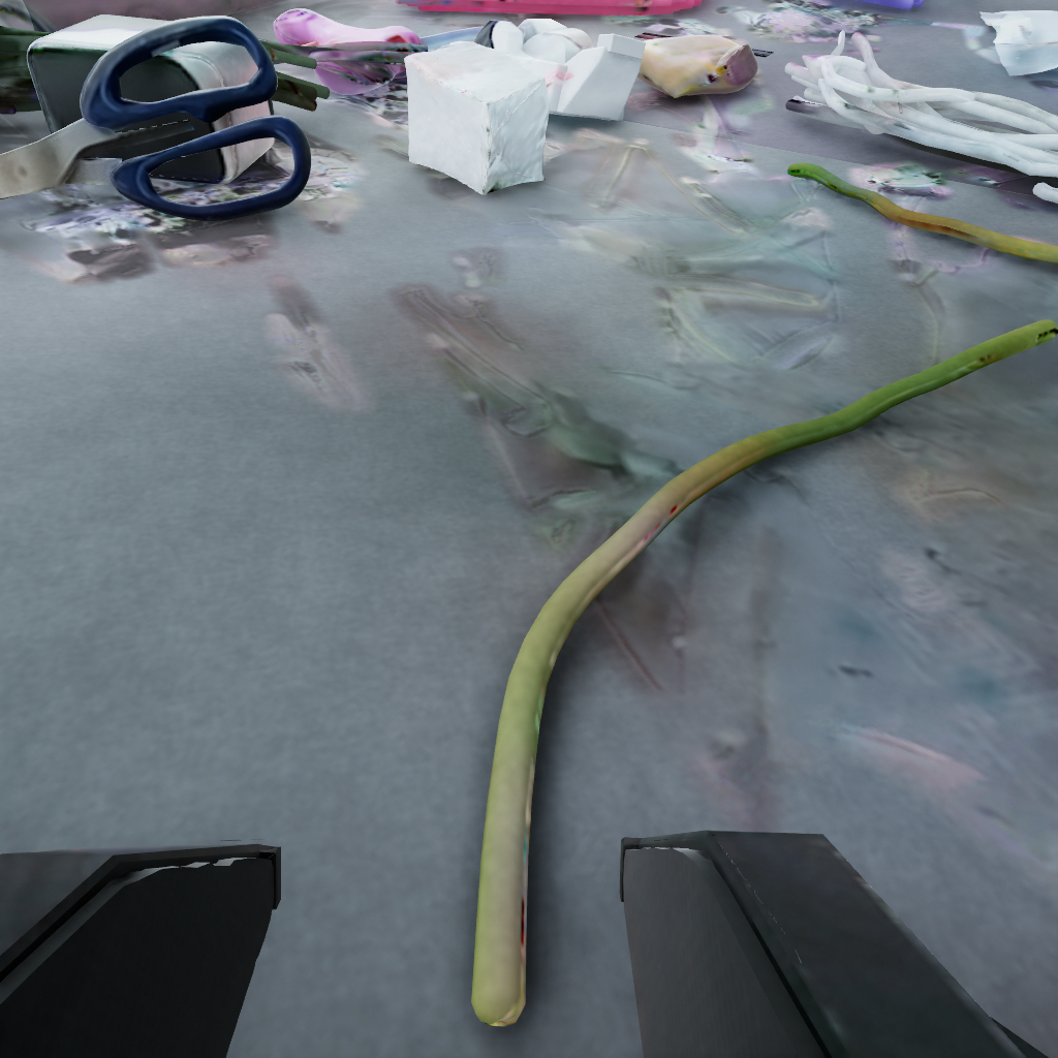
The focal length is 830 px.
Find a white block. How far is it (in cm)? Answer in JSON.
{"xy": [475, 122], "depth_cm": 35.9}
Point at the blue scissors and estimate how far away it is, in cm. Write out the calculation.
Location: (109, 107)
Edge pixels: (155, 26), (155, 210)
Span in the image = 210 - 26 = 184 px
Real span: about 7.3 cm
Depth = focal length * real span / span in the image = 830 * 7.3 / 184 = 32.9 cm
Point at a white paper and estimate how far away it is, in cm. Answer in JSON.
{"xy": [1019, 45], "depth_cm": 61.0}
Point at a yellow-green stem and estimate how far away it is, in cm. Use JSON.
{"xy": [492, 978], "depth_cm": 10.7}
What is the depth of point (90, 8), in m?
0.513
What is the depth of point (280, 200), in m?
0.342
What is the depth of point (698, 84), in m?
0.514
